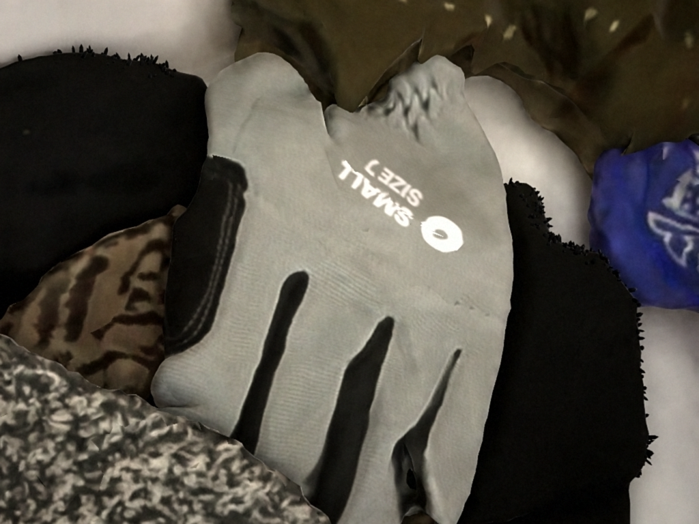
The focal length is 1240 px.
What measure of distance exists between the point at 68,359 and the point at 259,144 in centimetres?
7.7

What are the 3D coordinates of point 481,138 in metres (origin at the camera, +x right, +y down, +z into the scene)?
(0.042, -0.040, 0.395)

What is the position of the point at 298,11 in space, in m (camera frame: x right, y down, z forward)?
(-0.015, -0.074, 0.366)

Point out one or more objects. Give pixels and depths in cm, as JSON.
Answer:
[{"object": "grey glove", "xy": [372, 390], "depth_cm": 31.8}]

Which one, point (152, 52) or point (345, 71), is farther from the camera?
point (152, 52)

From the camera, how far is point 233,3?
0.40m

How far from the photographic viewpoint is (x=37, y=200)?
34.5cm

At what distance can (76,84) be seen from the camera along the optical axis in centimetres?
35.7

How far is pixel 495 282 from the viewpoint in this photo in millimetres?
357

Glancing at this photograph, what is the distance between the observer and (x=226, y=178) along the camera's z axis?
330mm

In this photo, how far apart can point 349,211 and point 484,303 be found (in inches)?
1.93

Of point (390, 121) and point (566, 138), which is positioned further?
point (566, 138)

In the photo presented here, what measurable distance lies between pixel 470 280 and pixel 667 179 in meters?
0.09

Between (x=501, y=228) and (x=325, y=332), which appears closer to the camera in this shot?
(x=325, y=332)

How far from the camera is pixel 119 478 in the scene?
278 millimetres

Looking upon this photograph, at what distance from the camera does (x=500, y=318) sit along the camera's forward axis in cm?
35.5

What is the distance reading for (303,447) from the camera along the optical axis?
30.9cm

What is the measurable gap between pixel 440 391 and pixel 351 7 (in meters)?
0.12
